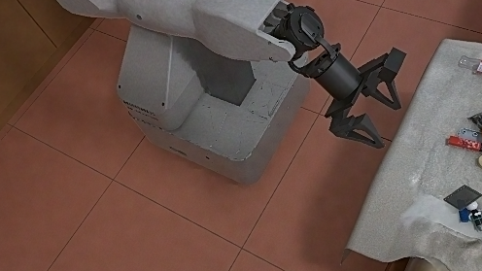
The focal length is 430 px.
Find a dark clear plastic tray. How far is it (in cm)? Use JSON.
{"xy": [463, 194], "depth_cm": 93.7}
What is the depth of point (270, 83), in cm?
147.9
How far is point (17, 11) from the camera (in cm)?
174.5
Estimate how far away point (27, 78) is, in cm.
190.6
